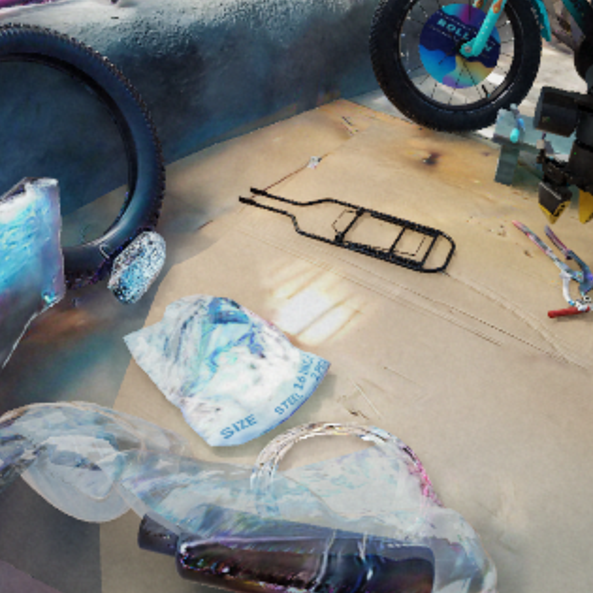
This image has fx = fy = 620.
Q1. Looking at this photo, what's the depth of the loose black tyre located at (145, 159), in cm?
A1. about 92.0 centimeters

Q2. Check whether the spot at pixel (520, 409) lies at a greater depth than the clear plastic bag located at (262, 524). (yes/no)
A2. yes

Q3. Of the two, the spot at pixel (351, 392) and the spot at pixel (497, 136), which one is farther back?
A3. the spot at pixel (497, 136)

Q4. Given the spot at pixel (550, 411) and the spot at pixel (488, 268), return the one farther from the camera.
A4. the spot at pixel (488, 268)

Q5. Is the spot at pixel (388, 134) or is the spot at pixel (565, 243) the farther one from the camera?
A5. the spot at pixel (388, 134)

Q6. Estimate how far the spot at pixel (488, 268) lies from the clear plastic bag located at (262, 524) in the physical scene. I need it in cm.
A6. about 65.4 centimeters

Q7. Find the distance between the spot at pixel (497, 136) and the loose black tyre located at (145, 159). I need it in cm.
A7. about 69.3 centimeters

